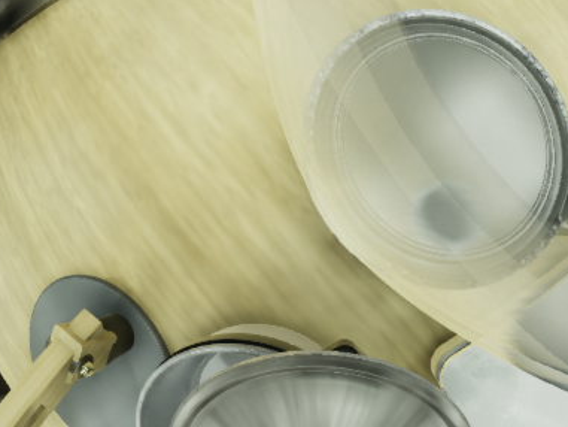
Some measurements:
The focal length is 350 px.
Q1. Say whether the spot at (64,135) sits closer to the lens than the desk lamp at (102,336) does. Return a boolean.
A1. false

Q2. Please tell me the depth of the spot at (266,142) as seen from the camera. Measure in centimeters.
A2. approx. 20.5 cm

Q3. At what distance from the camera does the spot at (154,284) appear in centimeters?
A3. approx. 21.4 cm

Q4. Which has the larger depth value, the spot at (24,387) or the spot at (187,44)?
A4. the spot at (187,44)

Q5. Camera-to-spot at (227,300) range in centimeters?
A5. approx. 20.6 cm

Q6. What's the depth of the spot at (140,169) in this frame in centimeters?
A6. approx. 21.8 cm

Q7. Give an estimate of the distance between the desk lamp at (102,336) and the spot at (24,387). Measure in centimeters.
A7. approx. 5.7 cm

